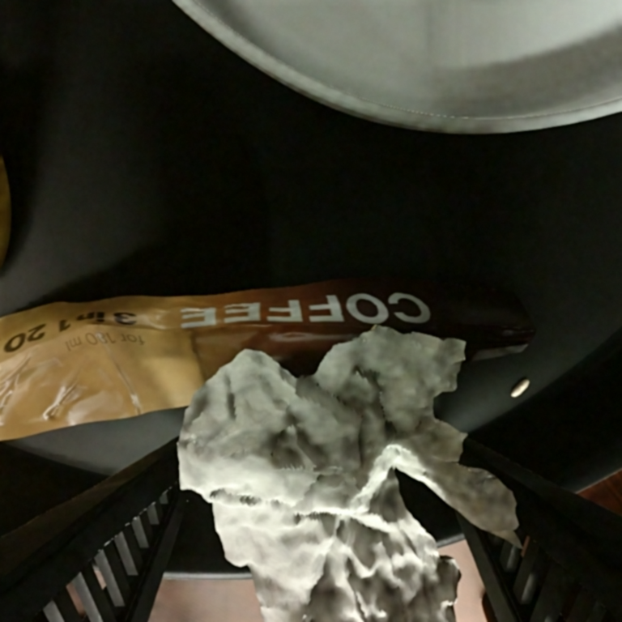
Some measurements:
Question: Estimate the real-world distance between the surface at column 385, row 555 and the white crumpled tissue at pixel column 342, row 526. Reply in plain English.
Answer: I'd say 1.5 centimetres.

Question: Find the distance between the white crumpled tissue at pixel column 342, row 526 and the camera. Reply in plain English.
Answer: 7.2 centimetres or so.

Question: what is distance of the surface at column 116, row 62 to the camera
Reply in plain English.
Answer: Looks like 6.3 centimetres.

